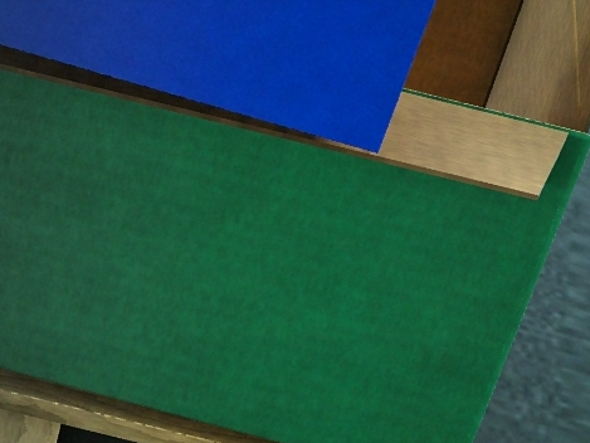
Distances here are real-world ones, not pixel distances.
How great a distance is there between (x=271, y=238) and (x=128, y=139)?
0.045 meters

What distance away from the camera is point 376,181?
58.3 cm

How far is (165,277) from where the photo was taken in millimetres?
605

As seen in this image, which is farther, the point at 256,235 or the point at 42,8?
the point at 256,235

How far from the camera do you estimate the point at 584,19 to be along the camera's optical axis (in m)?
0.612

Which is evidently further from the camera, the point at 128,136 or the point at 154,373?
the point at 154,373

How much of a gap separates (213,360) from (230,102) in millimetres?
140

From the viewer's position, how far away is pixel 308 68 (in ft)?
1.599

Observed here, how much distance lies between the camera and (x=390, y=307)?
60.5cm

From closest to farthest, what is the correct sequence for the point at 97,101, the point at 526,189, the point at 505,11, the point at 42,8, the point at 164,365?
the point at 42,8 < the point at 526,189 < the point at 97,101 < the point at 164,365 < the point at 505,11

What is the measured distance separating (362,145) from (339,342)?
0.409 feet

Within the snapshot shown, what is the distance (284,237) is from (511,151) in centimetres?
7.7

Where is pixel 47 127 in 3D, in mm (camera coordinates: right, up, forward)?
(-62, 23, 582)

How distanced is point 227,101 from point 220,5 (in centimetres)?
2.3

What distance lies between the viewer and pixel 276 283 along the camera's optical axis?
1.979ft

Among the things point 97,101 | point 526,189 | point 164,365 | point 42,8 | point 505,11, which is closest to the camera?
point 42,8

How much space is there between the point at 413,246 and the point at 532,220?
0.102ft

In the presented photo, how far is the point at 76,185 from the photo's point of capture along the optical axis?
59.1cm

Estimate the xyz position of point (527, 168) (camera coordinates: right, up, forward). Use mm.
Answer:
(53, 12, 533)

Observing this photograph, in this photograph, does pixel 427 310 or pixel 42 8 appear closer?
pixel 42 8

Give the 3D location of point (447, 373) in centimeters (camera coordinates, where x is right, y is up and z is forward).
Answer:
(4.0, -4.0, 61.5)

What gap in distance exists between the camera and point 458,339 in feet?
1.996

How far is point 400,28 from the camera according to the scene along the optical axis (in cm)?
48.0
